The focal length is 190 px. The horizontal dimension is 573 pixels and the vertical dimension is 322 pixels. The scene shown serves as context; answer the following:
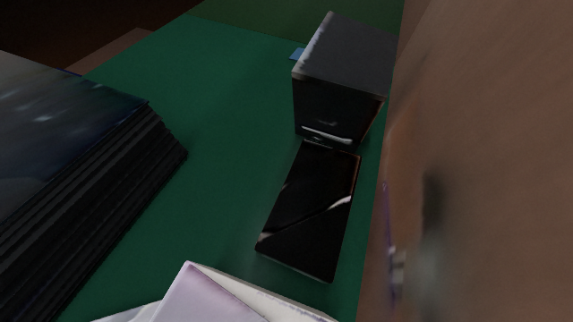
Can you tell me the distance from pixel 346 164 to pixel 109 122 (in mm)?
427

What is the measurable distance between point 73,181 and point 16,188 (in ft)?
0.166

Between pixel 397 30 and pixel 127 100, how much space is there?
3.441 ft

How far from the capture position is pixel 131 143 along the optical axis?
0.329m

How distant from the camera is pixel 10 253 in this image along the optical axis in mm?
235

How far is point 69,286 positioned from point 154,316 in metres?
0.224

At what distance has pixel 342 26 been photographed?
390mm

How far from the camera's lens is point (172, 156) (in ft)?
1.386

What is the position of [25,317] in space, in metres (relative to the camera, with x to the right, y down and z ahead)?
(-0.367, 0.221, 0.268)

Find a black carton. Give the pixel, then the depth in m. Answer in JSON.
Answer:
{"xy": [329, 97], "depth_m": 0.344}

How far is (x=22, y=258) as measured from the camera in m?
0.246

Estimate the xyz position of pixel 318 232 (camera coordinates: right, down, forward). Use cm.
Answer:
(5.5, 12.4, 33.1)

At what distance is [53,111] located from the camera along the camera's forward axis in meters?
0.315

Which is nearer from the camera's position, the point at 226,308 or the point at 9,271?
the point at 226,308

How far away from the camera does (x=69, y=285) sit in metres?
0.303

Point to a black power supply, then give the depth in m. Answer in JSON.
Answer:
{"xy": [318, 210], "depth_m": 0.350}

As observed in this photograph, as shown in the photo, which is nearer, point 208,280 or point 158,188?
point 208,280

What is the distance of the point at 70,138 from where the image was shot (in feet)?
0.946

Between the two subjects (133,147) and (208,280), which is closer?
(208,280)
